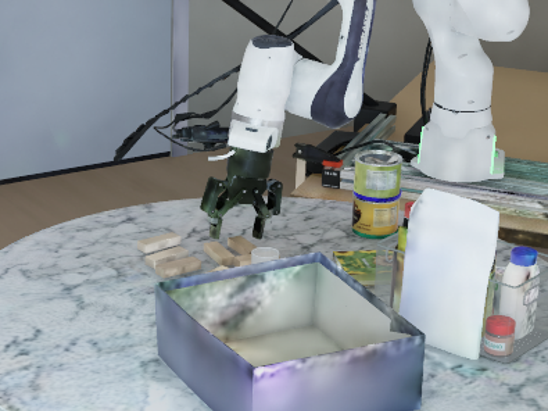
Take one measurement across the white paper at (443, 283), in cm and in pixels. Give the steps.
Real span: about 23.9 cm
Edges: (434, 346), (458, 195)
Span in the image = sqrt((458 - 434)^2 + (346 - 195)^2) = 153 px
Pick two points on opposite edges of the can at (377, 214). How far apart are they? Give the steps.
Real span: about 8.1 cm
Edges: (352, 212), (397, 216)
Span in the image = sqrt((397 - 352)^2 + (216 - 212)^2) = 45 px
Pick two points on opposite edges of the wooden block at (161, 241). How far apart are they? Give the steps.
Real span: about 7.8 cm
Edges: (137, 248), (180, 237)
Span in the image = sqrt((180 - 137)^2 + (248 - 237)^2) = 44 px
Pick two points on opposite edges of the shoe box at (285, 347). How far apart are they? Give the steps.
Real span: about 34.6 cm
Edges: (172, 370), (411, 323)
Span in the image = sqrt((411 - 172)^2 + (370 - 323)^2) = 244 px
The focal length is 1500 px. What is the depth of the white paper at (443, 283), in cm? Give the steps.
Depth = focal length * real span / span in the image = 1500 * 23.9 / 153 = 234.3 cm
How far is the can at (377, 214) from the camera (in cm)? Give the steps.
Depth = focal length * real span / span in the image = 1500 * 8.1 / 45 = 270.0 cm
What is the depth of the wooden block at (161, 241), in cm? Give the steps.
Depth = focal length * real span / span in the image = 1500 * 7.8 / 44 = 265.9 cm
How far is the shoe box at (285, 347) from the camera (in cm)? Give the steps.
Depth = focal length * real span / span in the image = 1500 * 34.6 / 244 = 212.7 cm
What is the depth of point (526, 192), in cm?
292.7
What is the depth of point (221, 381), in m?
2.000
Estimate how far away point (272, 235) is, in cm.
265.8
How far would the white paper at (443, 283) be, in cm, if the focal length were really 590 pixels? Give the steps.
Depth = focal length * real span / span in the image = 590 * 23.9 / 153 = 92.2 cm
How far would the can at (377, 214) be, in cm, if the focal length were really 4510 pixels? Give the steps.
Depth = focal length * real span / span in the image = 4510 * 8.1 / 45 = 811.8 cm
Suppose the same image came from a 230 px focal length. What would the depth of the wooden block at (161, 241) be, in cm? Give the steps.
Depth = focal length * real span / span in the image = 230 * 7.8 / 44 = 40.8 cm
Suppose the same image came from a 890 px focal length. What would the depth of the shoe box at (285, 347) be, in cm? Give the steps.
Depth = focal length * real span / span in the image = 890 * 34.6 / 244 = 126.2 cm
